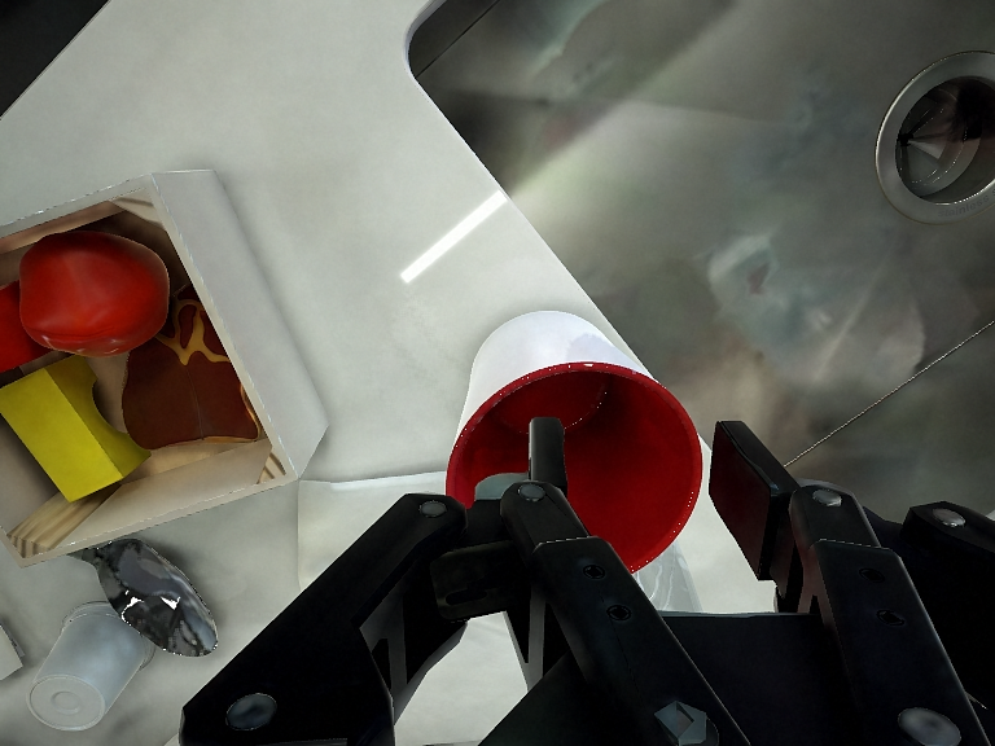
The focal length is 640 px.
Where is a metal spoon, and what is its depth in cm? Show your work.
Location: (160, 615)
Edge pixels: (107, 544), (203, 656)
Apparent span = √((203 - 107)² + (656 - 544)²) = 148 px
True span ≈ 7.9 cm
Depth = focal length · true span / apparent span = 640 · 7.9 / 148 = 34.2 cm
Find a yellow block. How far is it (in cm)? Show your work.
Location: (53, 398)
Edge pixels: (33, 372), (111, 484)
Apparent span = √((111 - 33)² + (484 - 372)²) = 136 px
True span ≈ 5.9 cm
Depth = focal length · true span / apparent span = 640 · 5.9 / 136 = 27.8 cm
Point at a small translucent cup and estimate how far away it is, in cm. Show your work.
Location: (70, 700)
Edge pixels: (54, 644), (117, 697)
Apparent span = √((117 - 54)² + (697 - 644)²) = 82 px
True span ≈ 4.3 cm
Depth = focal length · true span / apparent span = 640 · 4.3 / 82 = 33.6 cm
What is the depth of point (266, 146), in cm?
28.6
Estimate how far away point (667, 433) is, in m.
0.244
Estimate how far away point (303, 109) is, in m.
0.282
